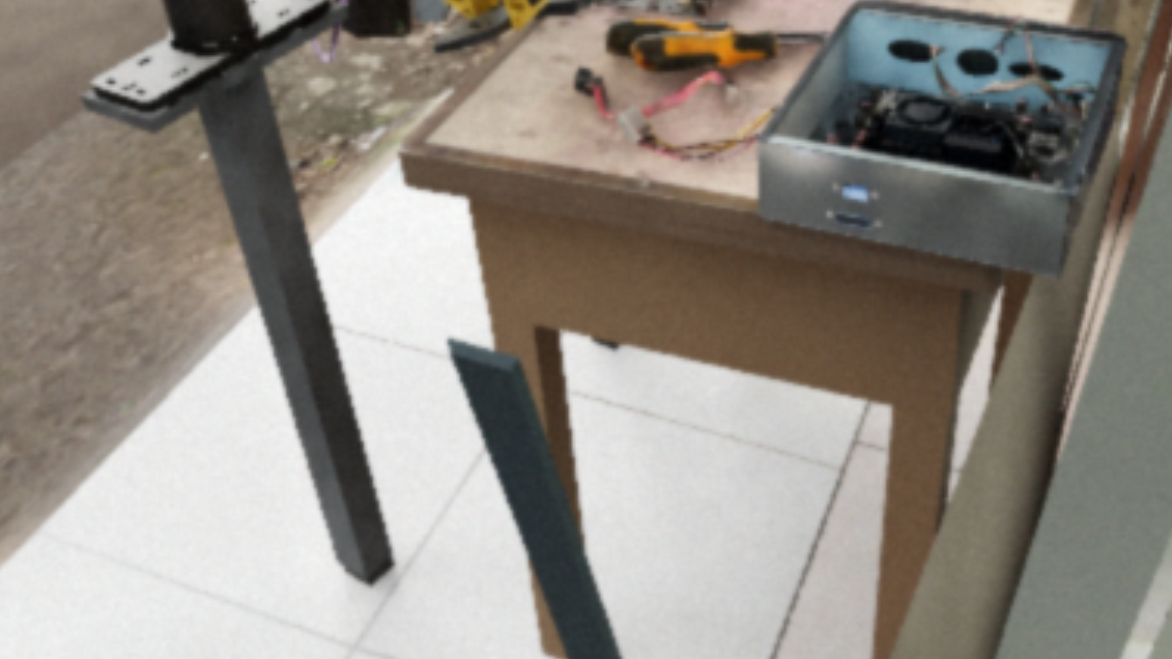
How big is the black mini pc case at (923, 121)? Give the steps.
True size ≈ 19.9 cm
Opposite edges: (786, 93), (1100, 157)
Apparent size = sqrt((1100 - 786)^2 + (157 - 93)^2) = 320 px
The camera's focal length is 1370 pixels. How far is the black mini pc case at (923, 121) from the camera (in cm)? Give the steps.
Distance = focal length * true size / apparent size = 1370 * 19.9 / 320 = 85.2 cm
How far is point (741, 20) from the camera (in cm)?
110.7
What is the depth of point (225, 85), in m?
1.064
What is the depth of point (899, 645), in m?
0.933
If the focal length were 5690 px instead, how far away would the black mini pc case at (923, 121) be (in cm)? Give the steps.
Distance = focal length * true size / apparent size = 5690 * 19.9 / 320 = 353.8 cm
